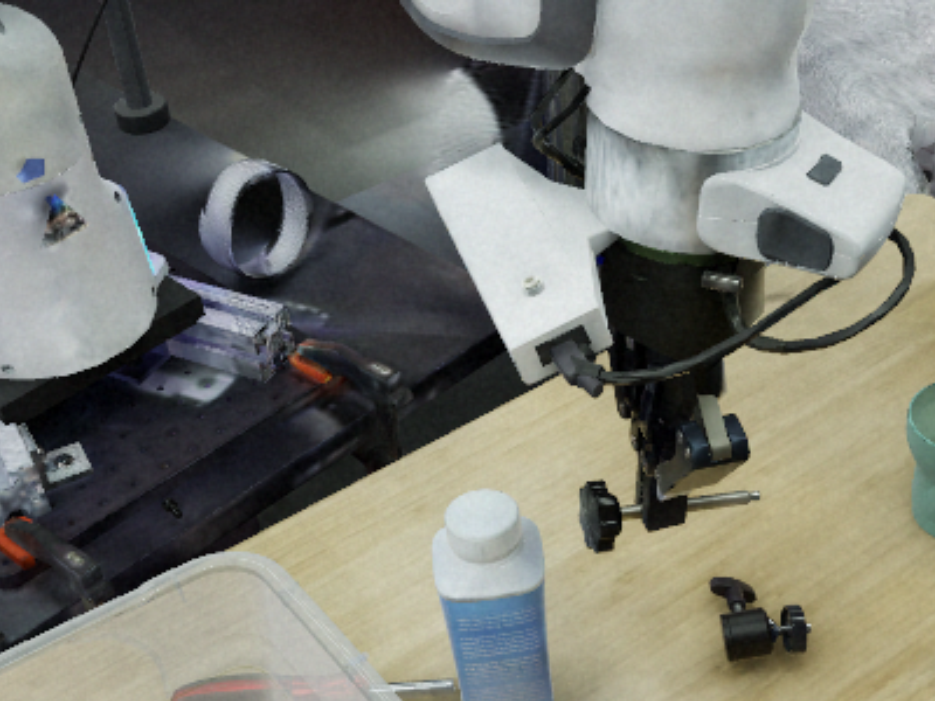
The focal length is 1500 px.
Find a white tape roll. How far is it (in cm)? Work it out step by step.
Location: (293, 202)
Edges: (230, 270), (281, 168)
Apparent size = √((281 − 230)² + (270 − 168)²) = 114 px
Actual size ≈ 9.3 cm
Distance from the camera = focal length × actual size / apparent size = 1500 × 9.3 / 114 = 122.4 cm
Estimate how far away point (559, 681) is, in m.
0.882
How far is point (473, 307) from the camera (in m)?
1.220
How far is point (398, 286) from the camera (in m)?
1.248
